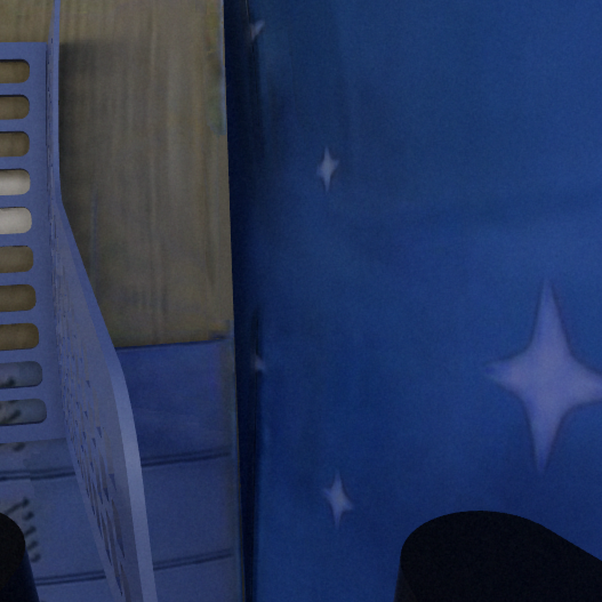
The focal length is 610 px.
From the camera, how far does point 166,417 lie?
388 millimetres

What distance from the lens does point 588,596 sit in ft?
0.22

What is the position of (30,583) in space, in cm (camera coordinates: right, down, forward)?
(-3.8, 4.2, 7.5)

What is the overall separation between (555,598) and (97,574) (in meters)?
0.38

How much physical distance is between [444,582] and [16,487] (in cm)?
34.8

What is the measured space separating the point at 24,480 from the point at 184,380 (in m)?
0.12

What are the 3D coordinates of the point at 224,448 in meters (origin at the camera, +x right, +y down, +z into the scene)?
(-0.051, 0.102, 0.407)

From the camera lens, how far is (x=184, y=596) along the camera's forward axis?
400mm

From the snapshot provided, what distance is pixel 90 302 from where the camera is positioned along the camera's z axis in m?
0.14

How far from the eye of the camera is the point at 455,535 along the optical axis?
3.30 inches

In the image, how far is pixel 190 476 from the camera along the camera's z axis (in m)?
0.40

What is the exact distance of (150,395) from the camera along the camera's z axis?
0.38 meters

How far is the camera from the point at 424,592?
0.07 meters

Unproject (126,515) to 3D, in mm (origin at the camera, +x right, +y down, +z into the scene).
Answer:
(-34, 43, 112)

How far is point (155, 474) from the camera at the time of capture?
38.7cm
